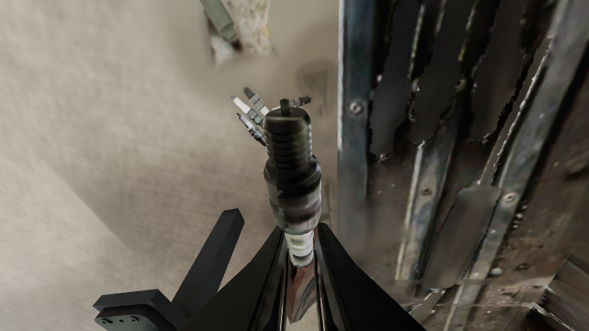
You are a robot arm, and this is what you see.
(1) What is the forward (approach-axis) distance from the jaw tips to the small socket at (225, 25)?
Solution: 26.3 cm
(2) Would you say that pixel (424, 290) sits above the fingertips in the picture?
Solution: no
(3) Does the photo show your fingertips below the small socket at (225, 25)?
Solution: yes
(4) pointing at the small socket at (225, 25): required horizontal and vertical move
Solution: left 10.7 cm / up 12.7 cm
